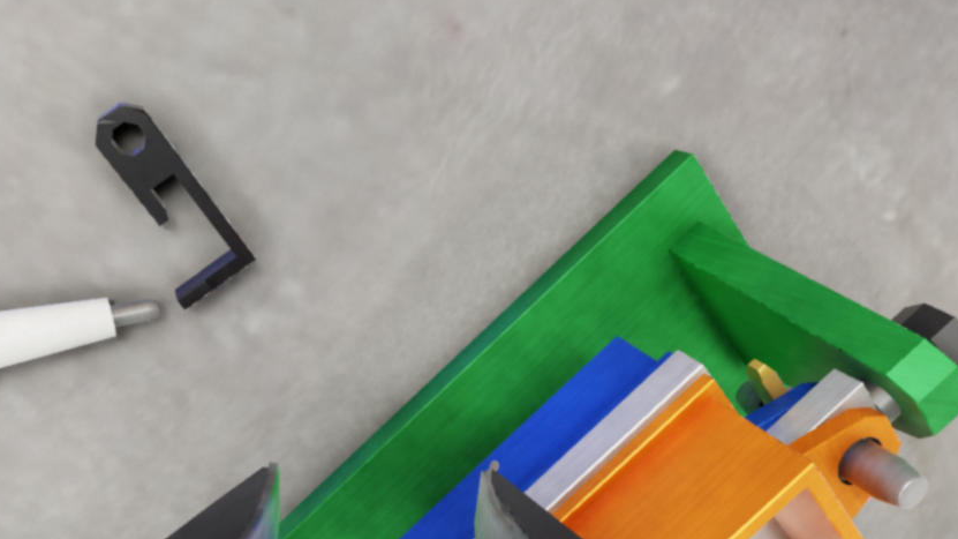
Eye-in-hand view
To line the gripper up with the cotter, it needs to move 4 inches to the right.
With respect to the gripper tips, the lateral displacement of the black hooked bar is 2 inches to the left.
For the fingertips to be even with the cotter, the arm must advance 3 inches.
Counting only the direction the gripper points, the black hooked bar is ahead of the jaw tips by 4 inches.
